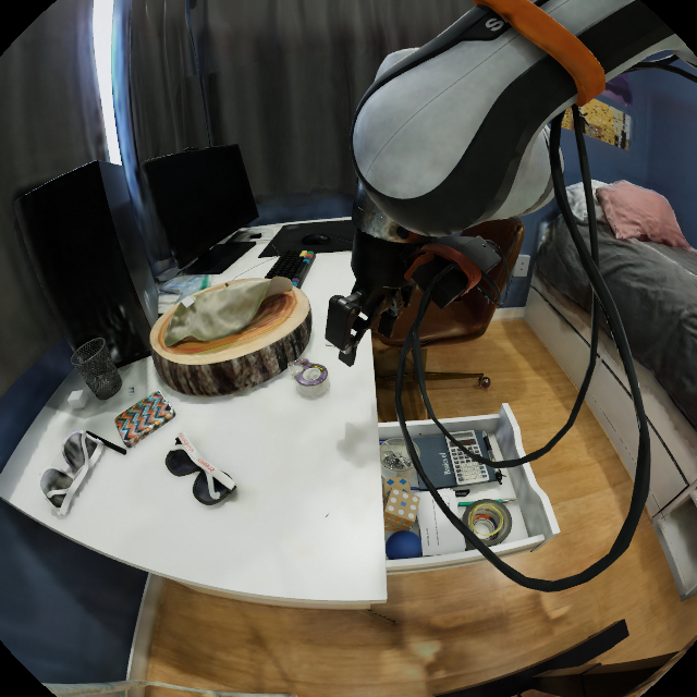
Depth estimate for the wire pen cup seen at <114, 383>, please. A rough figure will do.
0.50m.
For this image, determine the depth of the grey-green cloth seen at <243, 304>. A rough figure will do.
0.53m.
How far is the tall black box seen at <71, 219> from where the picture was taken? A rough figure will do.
0.38m.
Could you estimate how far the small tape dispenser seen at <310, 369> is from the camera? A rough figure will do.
0.50m.
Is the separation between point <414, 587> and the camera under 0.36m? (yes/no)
No.
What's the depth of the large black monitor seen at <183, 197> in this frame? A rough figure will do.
0.79m.
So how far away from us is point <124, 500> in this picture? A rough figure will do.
0.33m.
